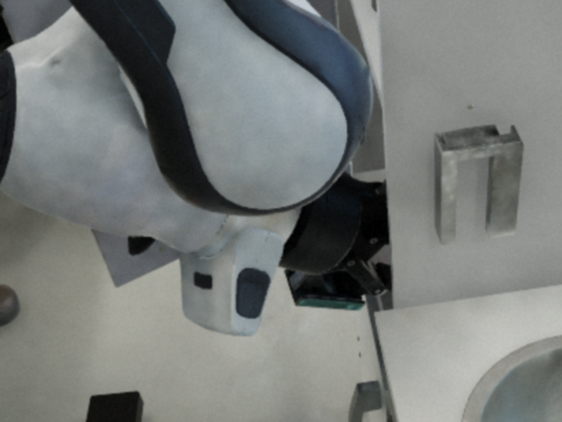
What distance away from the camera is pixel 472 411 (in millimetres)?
456

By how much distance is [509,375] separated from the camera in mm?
474

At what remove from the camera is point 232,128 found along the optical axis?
12.54 inches

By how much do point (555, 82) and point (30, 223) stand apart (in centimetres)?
112.0

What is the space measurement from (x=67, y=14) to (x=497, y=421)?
1.097 ft

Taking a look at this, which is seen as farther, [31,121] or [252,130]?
[31,121]

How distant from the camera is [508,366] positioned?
47.7 cm

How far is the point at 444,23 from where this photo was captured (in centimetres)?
39.5

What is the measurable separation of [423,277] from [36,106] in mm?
260

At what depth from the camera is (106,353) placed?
1.127m

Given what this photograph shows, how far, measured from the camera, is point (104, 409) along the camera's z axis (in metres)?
0.995

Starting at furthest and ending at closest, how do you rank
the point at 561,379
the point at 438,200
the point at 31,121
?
the point at 561,379 → the point at 438,200 → the point at 31,121

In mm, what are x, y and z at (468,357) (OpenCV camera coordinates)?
(117, 91, 489)

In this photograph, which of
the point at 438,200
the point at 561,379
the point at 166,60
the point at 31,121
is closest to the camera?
the point at 166,60

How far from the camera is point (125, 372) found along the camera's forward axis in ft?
3.593

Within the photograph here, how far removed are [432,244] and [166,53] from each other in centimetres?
24.7

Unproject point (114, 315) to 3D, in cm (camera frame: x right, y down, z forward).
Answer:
(-25.0, 15.7, 118.2)

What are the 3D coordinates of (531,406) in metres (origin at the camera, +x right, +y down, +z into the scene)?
(0.156, 0.122, 0.488)

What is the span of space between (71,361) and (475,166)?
0.823 meters

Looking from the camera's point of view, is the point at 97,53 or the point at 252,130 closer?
the point at 252,130

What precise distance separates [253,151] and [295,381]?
0.762m

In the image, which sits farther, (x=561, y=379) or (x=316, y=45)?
(x=561, y=379)

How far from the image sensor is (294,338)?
110.0cm
